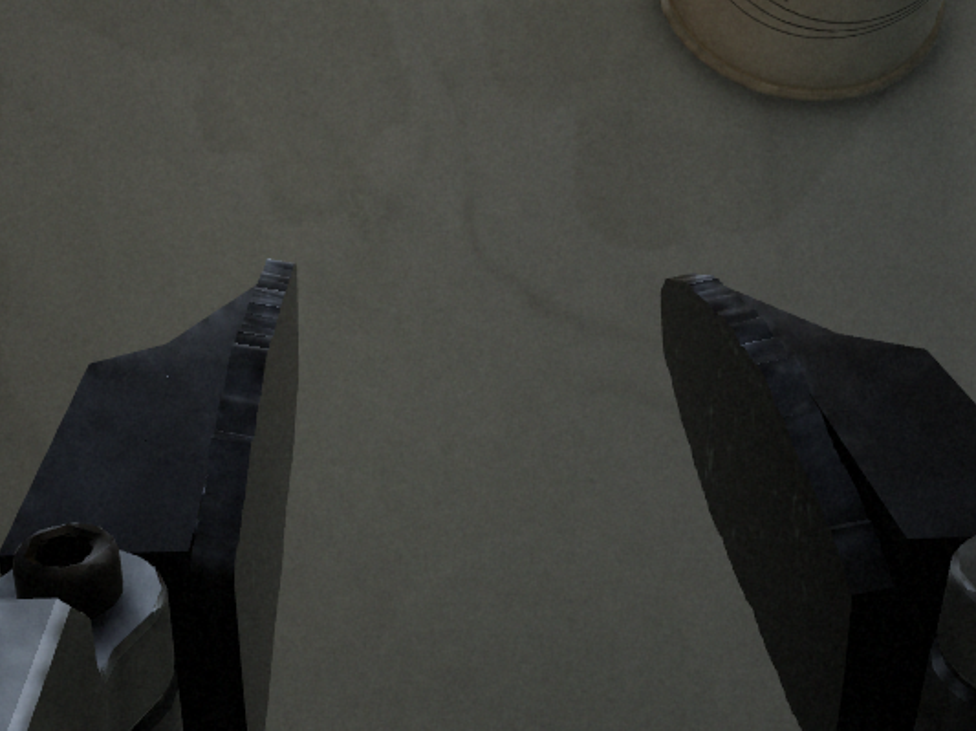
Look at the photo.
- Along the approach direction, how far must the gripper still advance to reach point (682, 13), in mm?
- 207 millimeters
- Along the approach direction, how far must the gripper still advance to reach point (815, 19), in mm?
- 179 millimeters
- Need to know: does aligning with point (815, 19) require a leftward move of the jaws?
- No
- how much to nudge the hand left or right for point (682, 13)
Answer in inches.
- Right 2.6 inches
